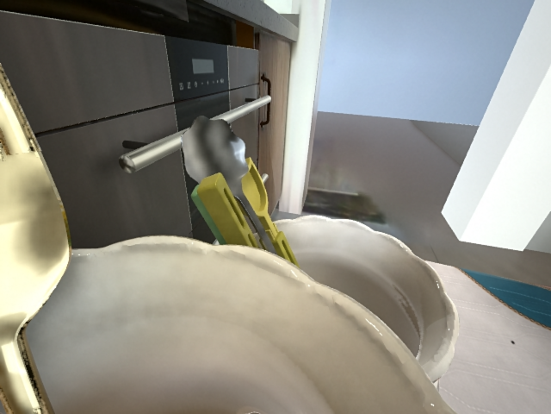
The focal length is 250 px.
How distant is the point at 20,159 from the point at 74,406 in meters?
0.064

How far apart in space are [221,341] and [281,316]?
22 mm

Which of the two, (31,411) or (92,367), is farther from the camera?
(92,367)

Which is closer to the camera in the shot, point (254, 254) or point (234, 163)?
point (254, 254)

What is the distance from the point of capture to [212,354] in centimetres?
6.8

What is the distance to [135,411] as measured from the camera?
0.084m

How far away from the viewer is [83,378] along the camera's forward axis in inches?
2.39

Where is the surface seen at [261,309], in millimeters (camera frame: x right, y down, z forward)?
(-3, 21, 51)

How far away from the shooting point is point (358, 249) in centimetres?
13.2

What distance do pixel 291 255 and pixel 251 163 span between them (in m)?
0.045

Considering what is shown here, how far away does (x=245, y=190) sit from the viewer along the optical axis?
0.105 m

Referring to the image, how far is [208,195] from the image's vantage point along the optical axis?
0.230 ft

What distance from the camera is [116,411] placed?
0.078 metres

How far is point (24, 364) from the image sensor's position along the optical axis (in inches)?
1.52

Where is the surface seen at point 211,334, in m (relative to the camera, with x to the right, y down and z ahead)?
(-0.015, 0.030, 0.060)

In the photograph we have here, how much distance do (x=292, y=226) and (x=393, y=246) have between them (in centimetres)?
5.0

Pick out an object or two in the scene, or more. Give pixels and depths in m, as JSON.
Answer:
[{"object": "yellow utensil", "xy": [215, 193], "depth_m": 0.070}, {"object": "silver spoon", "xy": [217, 147], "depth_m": 0.089}]

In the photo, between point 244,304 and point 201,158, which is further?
point 201,158
